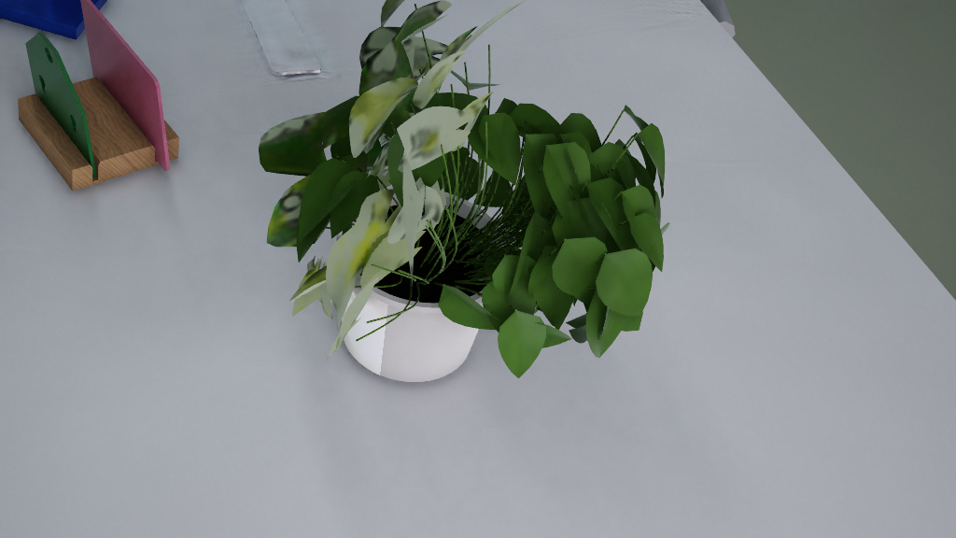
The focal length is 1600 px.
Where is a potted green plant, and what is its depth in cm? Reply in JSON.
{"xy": [437, 266], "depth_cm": 150.6}
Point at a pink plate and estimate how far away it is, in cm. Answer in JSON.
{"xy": [117, 55], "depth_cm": 167.1}
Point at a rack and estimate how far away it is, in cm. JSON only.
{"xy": [125, 140], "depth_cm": 169.0}
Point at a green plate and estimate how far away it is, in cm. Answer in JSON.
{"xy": [63, 103], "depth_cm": 165.0}
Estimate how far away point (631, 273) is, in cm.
137.7
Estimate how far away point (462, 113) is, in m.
1.304
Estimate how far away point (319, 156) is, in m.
1.515
